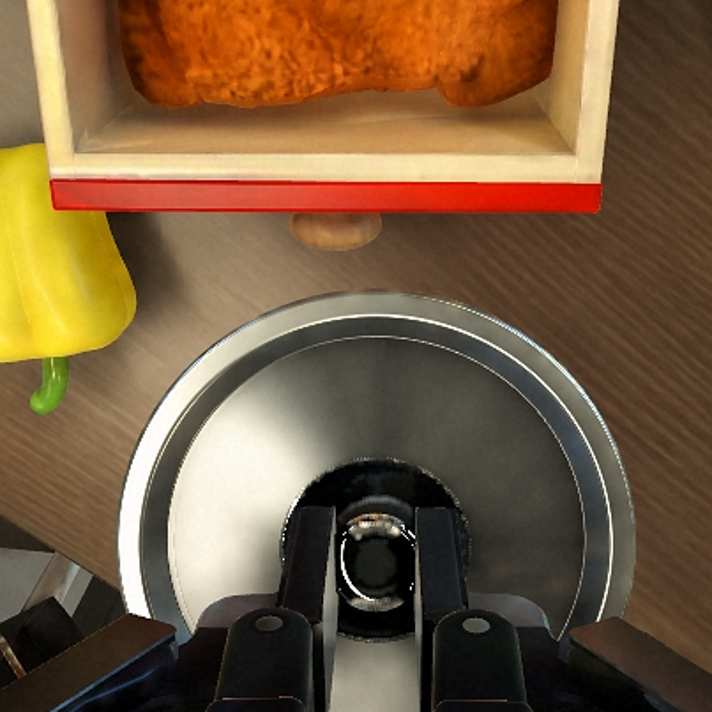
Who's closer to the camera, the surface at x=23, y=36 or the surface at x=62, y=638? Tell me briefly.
Pretty sure it's the surface at x=23, y=36.
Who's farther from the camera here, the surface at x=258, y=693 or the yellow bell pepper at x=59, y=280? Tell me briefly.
The yellow bell pepper at x=59, y=280 sits farther back.
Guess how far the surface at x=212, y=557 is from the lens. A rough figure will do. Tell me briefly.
It's roughly 20 cm from the lens.
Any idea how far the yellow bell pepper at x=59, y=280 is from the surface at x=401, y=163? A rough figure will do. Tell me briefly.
I get 11 cm.
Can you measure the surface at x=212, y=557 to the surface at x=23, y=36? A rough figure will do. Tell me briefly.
Roughly 17 cm in a straight line.
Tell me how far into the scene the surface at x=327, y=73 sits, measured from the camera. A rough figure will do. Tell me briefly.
Looks like 23 cm.
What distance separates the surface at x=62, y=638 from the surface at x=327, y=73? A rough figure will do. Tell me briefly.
~26 cm
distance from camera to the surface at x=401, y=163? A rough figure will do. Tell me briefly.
I'd say 21 cm.
